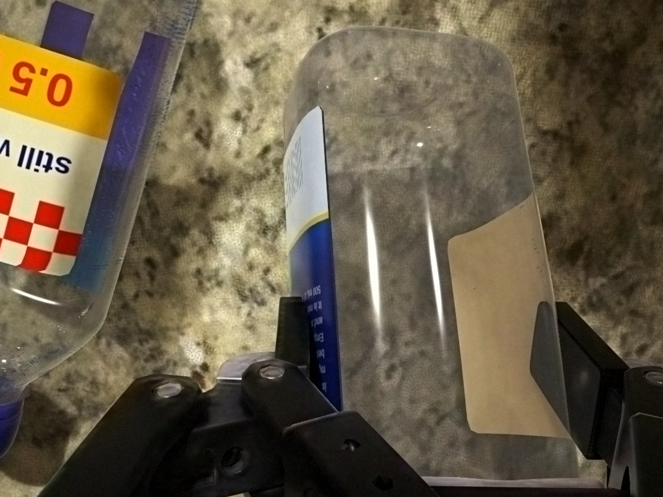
[INFO] farther target (the spot at x=326, y=358, the spot at x=266, y=49): The spot at x=266, y=49.
[INFO] farther target (the spot at x=575, y=276, the spot at x=36, y=94): The spot at x=575, y=276.
[INFO] depth at the spot at x=265, y=113: 237 mm.
[INFO] distance camera to the spot at x=120, y=391: 247 mm.
[INFO] Distance (the spot at x=36, y=94, the spot at x=120, y=391): 125 mm.
[INFO] sensor-to-spot at x=584, y=69 distance: 241 mm.
